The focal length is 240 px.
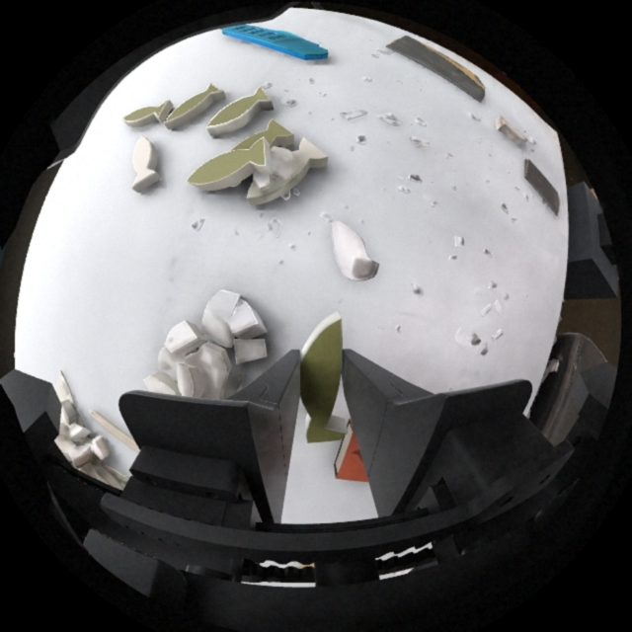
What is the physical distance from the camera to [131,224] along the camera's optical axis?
0.141 meters

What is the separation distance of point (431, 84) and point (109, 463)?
495 millimetres

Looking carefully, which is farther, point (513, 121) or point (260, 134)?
point (513, 121)

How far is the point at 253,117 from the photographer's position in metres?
0.140

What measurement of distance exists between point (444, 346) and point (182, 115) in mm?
272

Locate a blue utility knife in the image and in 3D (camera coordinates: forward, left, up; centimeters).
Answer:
(293, 45), at (13.2, 2.2, 26.6)

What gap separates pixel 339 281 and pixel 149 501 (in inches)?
5.51

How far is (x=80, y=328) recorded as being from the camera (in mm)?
140

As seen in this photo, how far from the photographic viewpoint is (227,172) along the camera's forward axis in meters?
0.123

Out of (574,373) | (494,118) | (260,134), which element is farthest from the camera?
(574,373)

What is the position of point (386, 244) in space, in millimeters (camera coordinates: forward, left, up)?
(150, -46, 47)

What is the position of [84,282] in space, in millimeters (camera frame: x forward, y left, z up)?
(139, 196, 28)

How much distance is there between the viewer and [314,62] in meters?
0.143

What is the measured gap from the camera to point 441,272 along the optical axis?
152 millimetres

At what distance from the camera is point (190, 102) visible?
128 mm

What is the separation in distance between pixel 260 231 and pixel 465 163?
18.0 centimetres

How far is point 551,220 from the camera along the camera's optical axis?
15.7 centimetres

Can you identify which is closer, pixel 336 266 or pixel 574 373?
pixel 336 266
